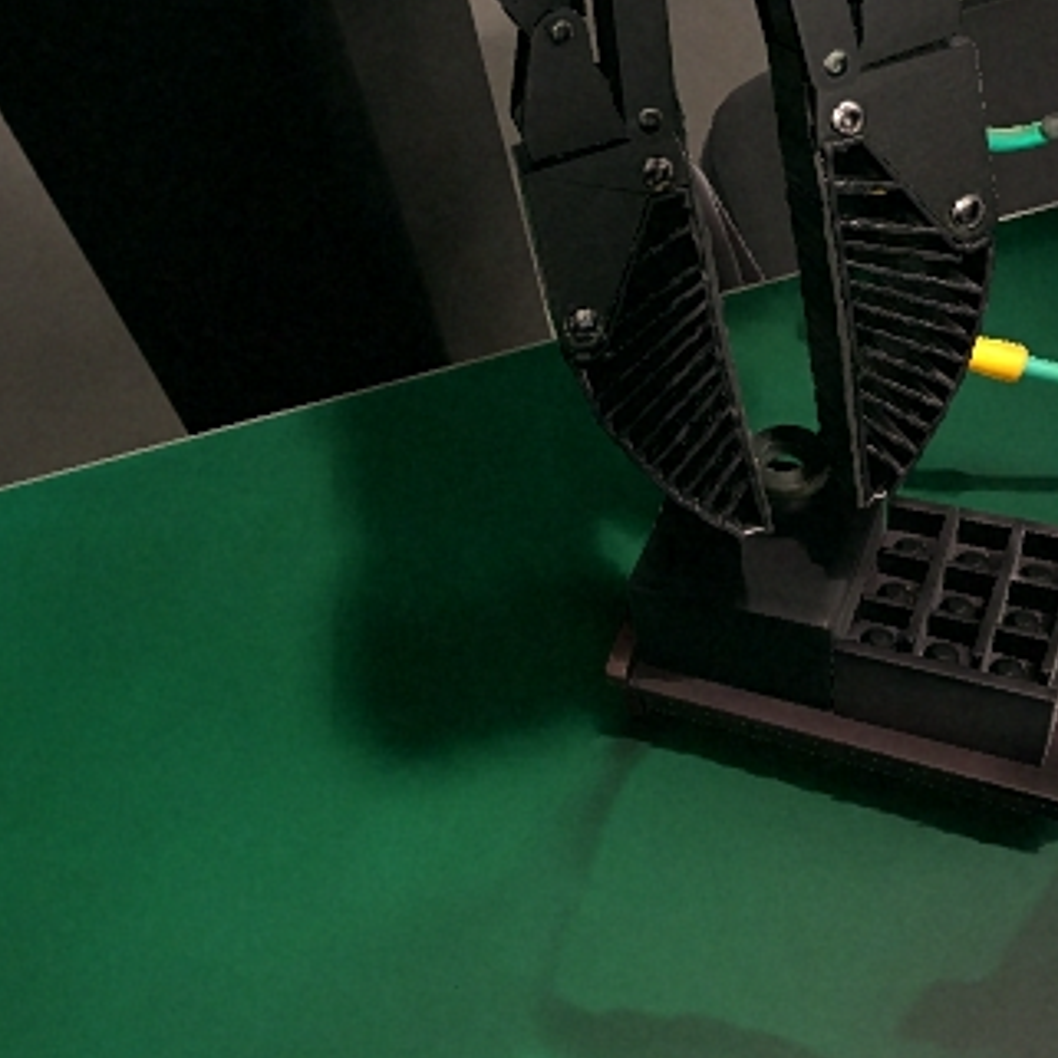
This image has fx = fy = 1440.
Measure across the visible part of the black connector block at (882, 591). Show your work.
Real size ≈ 5.5 cm
Endpoints: (839, 761), (906, 497)
Apparent size = √((906 - 839)² + (761 - 497)²) = 272 px
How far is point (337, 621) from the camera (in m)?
0.356
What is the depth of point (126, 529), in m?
0.387
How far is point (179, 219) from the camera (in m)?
0.581
